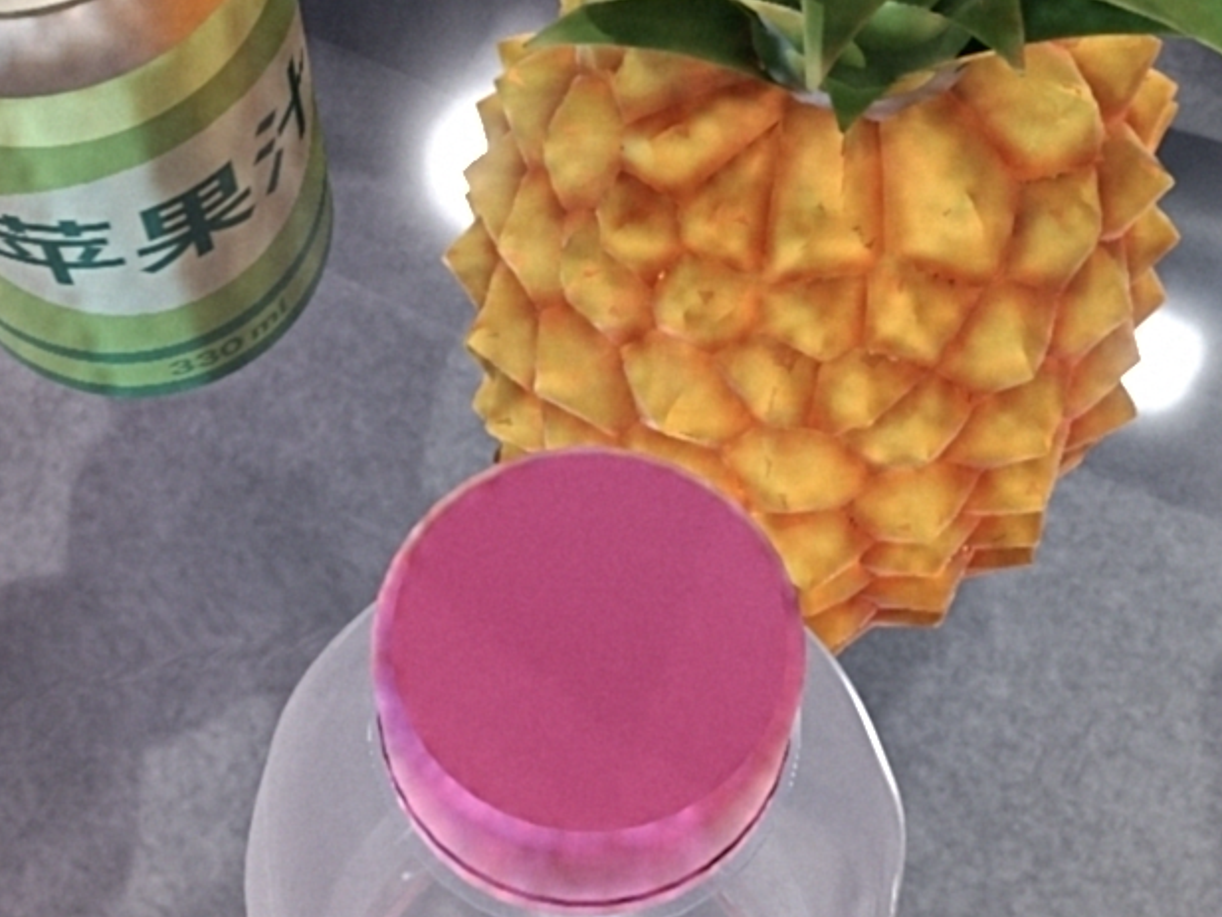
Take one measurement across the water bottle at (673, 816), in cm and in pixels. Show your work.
Real size: about 5.8 cm
Edge pixels: (253, 816), (902, 816)
Apparent size = 902 - 253 = 649 px
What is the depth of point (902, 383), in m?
0.283
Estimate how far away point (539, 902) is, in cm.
16.9
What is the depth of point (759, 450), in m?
0.296
